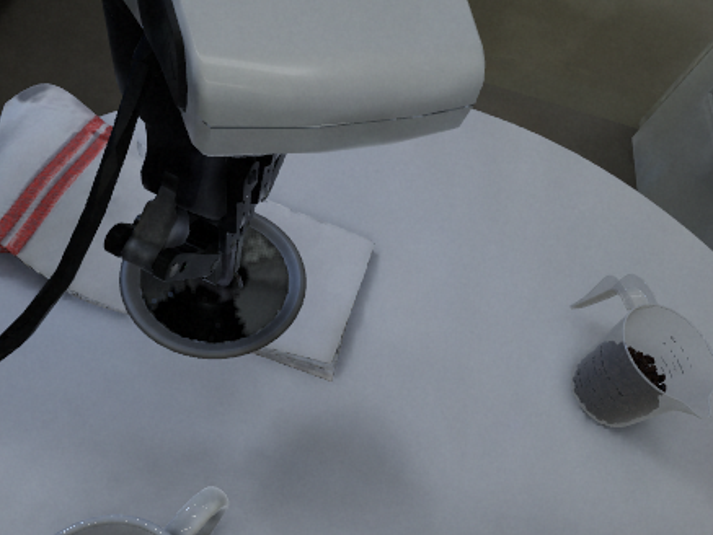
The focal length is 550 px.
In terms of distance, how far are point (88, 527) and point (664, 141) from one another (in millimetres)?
1973

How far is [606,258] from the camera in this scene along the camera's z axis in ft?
1.91

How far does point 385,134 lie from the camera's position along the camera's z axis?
0.387 ft

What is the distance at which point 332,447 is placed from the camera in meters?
0.40

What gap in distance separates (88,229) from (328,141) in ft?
0.23

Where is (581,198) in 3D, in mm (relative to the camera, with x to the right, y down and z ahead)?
(255, -78, 624)

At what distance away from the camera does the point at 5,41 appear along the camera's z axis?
1510mm

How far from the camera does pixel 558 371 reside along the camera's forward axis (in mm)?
486

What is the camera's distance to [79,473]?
0.35 m

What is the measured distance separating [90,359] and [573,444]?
1.244 ft

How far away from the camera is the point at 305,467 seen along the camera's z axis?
38.7 cm

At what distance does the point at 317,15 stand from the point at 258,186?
146 millimetres

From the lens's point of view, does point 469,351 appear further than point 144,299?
Yes

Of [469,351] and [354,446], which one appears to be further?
[469,351]

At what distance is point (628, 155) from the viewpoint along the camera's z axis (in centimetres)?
196.2

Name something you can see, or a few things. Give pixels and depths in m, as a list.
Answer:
- measuring cup (615, 393): 0.426 m

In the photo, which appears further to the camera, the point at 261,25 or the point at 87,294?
the point at 87,294

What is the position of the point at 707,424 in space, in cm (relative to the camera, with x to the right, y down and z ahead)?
(32.1, 14.4, 49.5)
